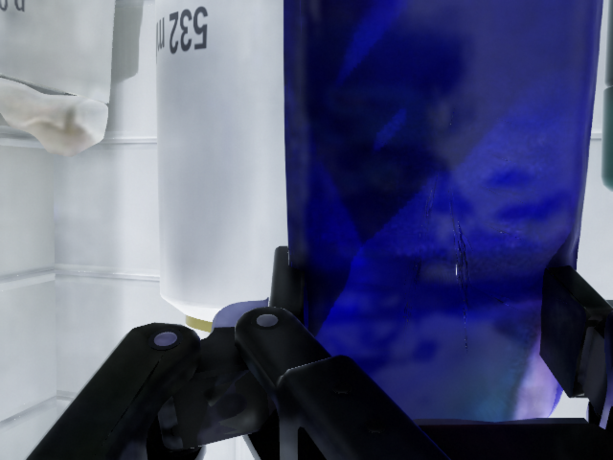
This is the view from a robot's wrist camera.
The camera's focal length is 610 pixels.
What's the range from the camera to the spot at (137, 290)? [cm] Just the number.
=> 33.2
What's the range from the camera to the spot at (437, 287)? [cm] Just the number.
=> 14.3
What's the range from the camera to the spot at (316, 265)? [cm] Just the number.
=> 14.1
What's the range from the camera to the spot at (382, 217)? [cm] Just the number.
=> 13.8
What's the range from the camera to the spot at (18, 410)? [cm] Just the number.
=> 32.6
